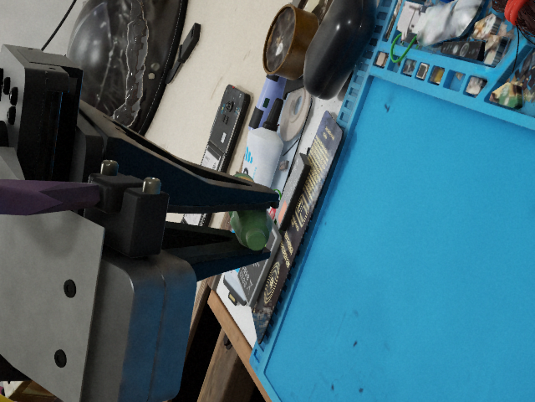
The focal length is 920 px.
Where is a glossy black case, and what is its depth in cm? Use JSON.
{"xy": [347, 18], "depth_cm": 60.0}
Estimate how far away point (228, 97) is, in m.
0.88
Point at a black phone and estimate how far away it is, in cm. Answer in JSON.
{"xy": [212, 159], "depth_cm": 86.9}
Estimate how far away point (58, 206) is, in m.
0.23
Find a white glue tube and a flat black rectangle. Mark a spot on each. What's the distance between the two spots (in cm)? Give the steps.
White glue tube: pixel (258, 151), depth ≈ 71.7 cm
Flat black rectangle: pixel (267, 304), depth ≈ 65.3 cm
Gap in the image plane ≈ 11.3 cm
Depth gap = 71.7 − 65.3 = 6.4 cm
Total distance = √(gap in the image plane² + depth gap²) = √(11.3² + 6.4²) = 13.0 cm
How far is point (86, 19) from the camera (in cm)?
121.6
